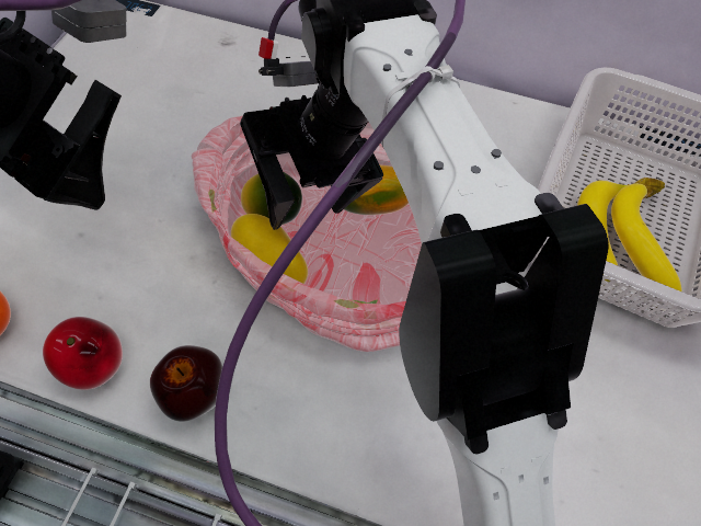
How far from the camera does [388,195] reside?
2.301 feet

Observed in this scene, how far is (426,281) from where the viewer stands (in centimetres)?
26.4

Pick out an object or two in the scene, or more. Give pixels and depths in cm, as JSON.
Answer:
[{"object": "red apple", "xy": [68, 356], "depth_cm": 54.5}, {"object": "white plastic basket", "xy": [586, 114], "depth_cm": 81.7}]

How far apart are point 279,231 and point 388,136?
33.4 centimetres

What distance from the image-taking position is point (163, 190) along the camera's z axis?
75.2cm

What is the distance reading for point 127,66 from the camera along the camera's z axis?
0.878 m

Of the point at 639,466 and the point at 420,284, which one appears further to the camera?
the point at 639,466

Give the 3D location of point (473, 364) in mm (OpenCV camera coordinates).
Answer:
(65, 54, 280)

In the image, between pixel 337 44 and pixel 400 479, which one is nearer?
pixel 337 44

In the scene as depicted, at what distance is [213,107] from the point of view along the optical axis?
2.756ft

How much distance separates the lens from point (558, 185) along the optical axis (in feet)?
2.507

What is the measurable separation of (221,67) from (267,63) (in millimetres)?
393

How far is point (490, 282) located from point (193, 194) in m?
0.588

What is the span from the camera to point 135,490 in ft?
1.821

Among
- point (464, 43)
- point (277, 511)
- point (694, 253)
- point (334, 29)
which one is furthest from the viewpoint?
point (464, 43)

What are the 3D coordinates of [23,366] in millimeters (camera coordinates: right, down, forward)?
(-389, 123, 610)

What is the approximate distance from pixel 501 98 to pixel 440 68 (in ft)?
2.045

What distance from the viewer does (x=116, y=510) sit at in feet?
1.784
